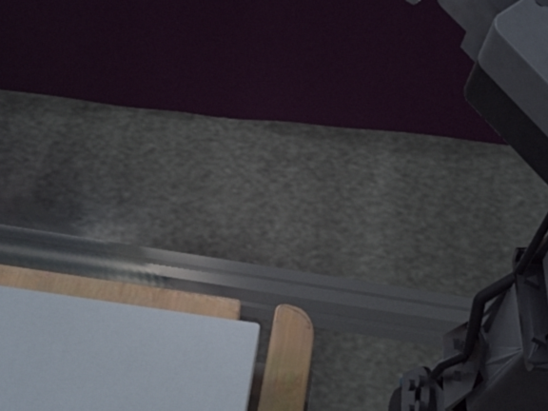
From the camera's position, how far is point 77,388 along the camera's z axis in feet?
4.22

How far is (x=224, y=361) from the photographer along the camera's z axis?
1.31 m

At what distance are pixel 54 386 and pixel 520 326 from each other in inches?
28.87

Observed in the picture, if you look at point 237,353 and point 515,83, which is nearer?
point 515,83

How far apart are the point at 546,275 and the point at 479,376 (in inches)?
1.46

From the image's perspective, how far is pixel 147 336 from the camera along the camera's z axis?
132.6 cm

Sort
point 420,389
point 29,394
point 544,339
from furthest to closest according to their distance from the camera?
point 29,394 → point 420,389 → point 544,339

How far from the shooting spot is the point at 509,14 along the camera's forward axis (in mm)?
597

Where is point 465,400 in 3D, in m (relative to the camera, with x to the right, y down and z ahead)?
(0.058, 0.059, 0.628)

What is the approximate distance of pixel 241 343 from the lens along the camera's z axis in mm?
1328

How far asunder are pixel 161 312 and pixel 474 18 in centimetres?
75.4

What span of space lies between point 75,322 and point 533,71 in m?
0.78

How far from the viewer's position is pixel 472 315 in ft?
1.97

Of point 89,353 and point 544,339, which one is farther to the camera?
point 89,353

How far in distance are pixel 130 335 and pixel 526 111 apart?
0.75 metres

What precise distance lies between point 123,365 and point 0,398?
81 millimetres

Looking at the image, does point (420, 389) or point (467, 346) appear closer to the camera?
point (467, 346)

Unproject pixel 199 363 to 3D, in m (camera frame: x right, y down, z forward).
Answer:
(-0.047, 0.100, 1.311)

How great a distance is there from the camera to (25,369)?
1295 mm

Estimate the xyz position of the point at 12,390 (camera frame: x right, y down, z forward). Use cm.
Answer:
(-16.0, 11.4, 128.1)

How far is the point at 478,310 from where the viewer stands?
0.60m

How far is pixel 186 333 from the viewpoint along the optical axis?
4.366 feet

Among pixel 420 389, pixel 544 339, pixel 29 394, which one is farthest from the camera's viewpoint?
pixel 29 394
